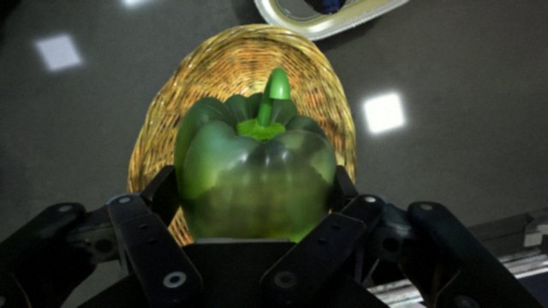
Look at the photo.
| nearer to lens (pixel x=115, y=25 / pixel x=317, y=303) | pixel x=317, y=303 |
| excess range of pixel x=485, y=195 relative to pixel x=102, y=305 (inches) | 9.4 |
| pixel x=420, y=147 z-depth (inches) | 11.7 |
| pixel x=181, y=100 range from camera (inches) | 9.3 |
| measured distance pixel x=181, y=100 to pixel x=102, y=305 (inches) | 7.2 |
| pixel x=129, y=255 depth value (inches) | 3.3 |
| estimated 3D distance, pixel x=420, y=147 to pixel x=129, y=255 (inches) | 11.0 |
